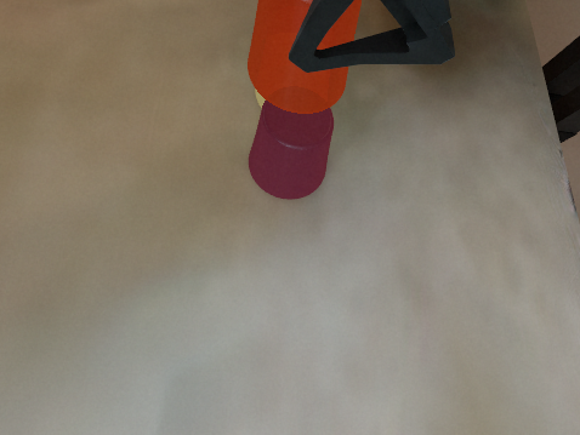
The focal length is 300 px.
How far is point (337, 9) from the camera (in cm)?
12.4
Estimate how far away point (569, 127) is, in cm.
62.6
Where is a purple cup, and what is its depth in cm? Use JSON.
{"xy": [293, 147], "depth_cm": 22.4}
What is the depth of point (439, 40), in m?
0.128
